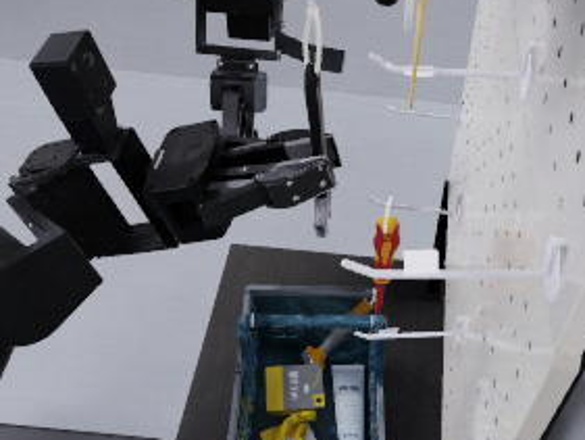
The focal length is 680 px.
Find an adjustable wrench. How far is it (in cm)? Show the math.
Location: (315, 80)
Edges: (309, 0), (317, 156)
Size in the image = √((317 - 309)² + (156 - 0)²) = 156 px
Real size ≈ 10.7 cm
Distance = focal length × real size / size in the image = 680 × 10.7 / 156 = 46.6 cm
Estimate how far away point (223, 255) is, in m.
2.373
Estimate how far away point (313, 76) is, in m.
0.443
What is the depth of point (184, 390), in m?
2.039
